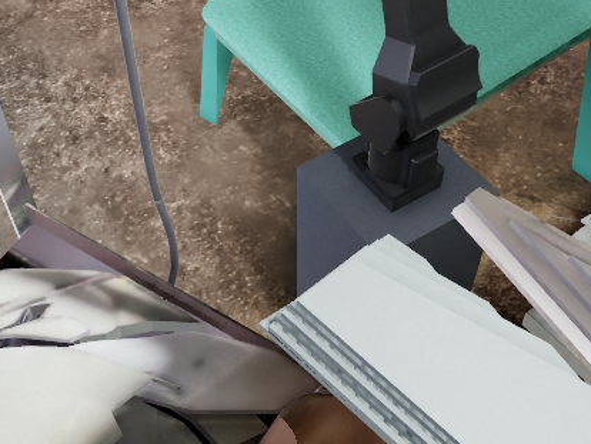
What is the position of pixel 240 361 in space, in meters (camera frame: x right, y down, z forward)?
(-0.034, 0.086, 0.504)

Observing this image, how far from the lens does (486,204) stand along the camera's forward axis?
40.0 cm

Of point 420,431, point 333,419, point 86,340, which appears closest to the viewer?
point 420,431

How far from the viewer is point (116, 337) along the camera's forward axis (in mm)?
529

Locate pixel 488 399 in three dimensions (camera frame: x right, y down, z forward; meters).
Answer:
(0.074, 0.068, 0.326)

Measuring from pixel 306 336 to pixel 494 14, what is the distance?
0.88 metres

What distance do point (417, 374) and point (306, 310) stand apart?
0.05 metres

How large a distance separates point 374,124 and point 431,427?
1.486ft

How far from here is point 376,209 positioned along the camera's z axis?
81.8 centimetres

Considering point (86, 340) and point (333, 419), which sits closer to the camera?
point (333, 419)

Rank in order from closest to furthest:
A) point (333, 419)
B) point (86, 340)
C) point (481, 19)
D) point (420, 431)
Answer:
point (420, 431), point (333, 419), point (86, 340), point (481, 19)

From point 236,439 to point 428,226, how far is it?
1.246 ft

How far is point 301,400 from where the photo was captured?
0.48 m

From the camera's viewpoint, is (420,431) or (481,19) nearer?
(420,431)

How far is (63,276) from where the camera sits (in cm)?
54.0

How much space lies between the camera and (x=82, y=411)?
474 millimetres

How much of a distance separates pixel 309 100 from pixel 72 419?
2.075 feet

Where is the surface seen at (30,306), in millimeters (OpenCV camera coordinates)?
(-172, 54, 525)

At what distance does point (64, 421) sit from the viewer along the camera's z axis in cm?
46.9

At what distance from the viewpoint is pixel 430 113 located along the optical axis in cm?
70.1

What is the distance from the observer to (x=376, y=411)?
1.104 ft

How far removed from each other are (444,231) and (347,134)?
0.23 metres
